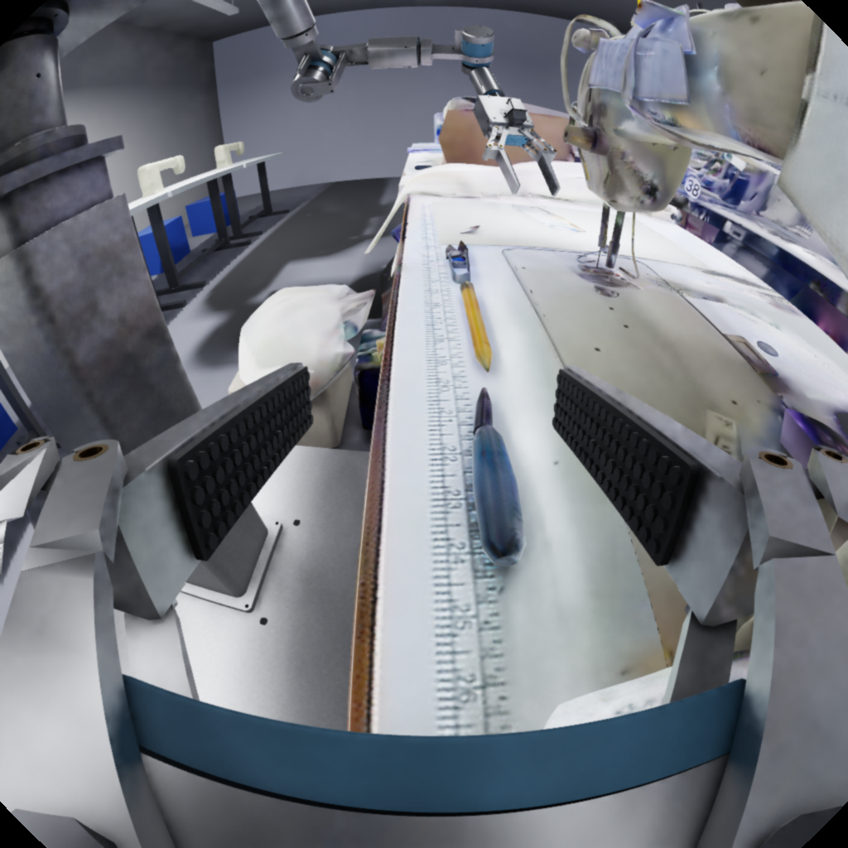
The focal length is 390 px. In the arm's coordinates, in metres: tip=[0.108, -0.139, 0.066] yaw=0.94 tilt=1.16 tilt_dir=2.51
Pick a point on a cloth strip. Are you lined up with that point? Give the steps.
Cloth strip: pixel (626, 74)
Spot straight below the gripper: (433, 482)
Error right in the picture ≈ 0.117 m
Error up in the picture ≈ 0.144 m
Picture right, in the arm's axes = (cos(yaw), sin(yaw)) = (cos(0.94), sin(0.94)) = (0.590, 0.808)
Picture up, in the arm's axes = (-sin(yaw), cos(yaw)) = (-0.808, 0.590)
Move = error right × picture right + error up × picture up = 0.117 × (0.590, 0.808) + 0.144 × (-0.808, 0.590) = (-0.047, 0.179) m
Goal = tip + move = (0.108, -0.139) + (-0.047, 0.179) = (0.061, 0.040) m
Distance to move = √((-0.047)² + 0.179²) = 0.185 m
Lined up (within 0.02 m)? 0.185 ≥ 0.02, so no
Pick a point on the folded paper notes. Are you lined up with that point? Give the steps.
Folded paper notes: pixel (652, 59)
Spot straight below the gripper: (433, 482)
Error right in the picture ≈ 0.116 m
Error up in the picture ≈ 0.109 m
Picture right, in the arm's axes = (cos(yaw), sin(yaw)) = (cos(0.94), sin(0.94)) = (0.590, 0.808)
Picture up, in the arm's axes = (-sin(yaw), cos(yaw)) = (-0.808, 0.590)
Move = error right × picture right + error up × picture up = 0.116 × (0.590, 0.808) + 0.109 × (-0.808, 0.590) = (-0.020, 0.158) m
Goal = tip + move = (0.108, -0.139) + (-0.020, 0.158) = (0.088, 0.019) m
Distance to move = √((-0.020)² + 0.158²) = 0.159 m
Lined up (within 0.02 m)? 0.159 ≥ 0.02, so no
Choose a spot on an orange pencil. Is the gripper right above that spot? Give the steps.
Orange pencil: pixel (471, 298)
Spot straight below the gripper: (433, 482)
Error right in the picture ≈ 0.028 m
Error up in the picture ≈ 0.159 m
Picture right, in the arm's axes = (cos(yaw), sin(yaw)) = (cos(0.94), sin(0.94)) = (0.590, 0.808)
Picture up, in the arm's axes = (-sin(yaw), cos(yaw)) = (-0.808, 0.590)
Move = error right × picture right + error up × picture up = 0.028 × (0.590, 0.808) + 0.159 × (-0.808, 0.590) = (-0.112, 0.116) m
Goal = tip + move = (0.108, -0.139) + (-0.112, 0.116) = (-0.004, -0.023) m
Distance to move = √((-0.112)² + 0.116²) = 0.161 m
Lined up (within 0.02 m)? 0.161 ≥ 0.02, so no
